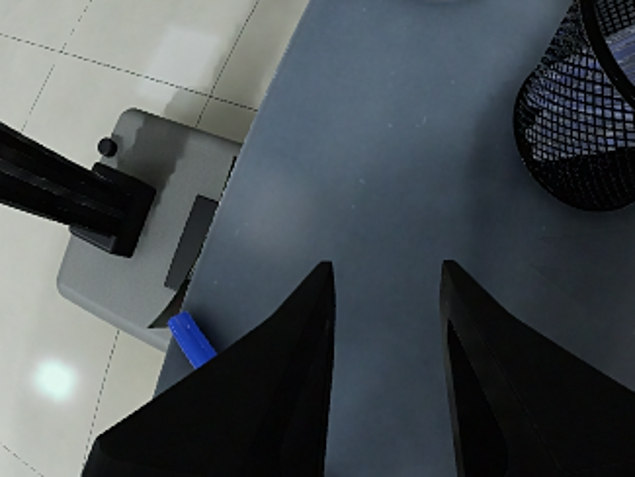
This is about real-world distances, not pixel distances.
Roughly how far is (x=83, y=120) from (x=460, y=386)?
1410 millimetres

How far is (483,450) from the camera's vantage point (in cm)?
9.0

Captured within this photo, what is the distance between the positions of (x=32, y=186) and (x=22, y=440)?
38.36 inches

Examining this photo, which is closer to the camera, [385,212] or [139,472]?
[139,472]

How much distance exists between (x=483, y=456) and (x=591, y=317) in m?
0.135

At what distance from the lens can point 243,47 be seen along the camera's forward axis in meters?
1.212

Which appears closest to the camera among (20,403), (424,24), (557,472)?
(557,472)

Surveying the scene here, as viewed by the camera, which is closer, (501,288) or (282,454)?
(282,454)

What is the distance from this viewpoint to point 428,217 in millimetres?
206

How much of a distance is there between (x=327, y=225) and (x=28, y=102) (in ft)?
4.899

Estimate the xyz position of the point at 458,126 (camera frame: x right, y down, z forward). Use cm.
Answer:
(6.5, -5.2, 21.0)

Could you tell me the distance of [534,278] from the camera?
0.196 meters

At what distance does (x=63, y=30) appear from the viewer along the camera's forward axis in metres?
1.321

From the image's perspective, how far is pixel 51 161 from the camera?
0.627 metres

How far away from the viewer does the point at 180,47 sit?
1240 mm

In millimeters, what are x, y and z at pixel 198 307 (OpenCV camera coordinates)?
(-55, 33, 215)

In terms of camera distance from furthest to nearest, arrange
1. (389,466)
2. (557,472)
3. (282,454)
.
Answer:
(389,466) > (282,454) > (557,472)

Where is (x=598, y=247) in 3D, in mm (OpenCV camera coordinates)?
(129, 8, 193)

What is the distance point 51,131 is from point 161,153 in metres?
0.566

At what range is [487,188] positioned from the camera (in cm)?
20.4

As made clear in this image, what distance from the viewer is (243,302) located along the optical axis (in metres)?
0.213

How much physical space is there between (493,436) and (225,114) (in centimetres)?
118.9

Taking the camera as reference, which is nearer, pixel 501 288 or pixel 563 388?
pixel 563 388
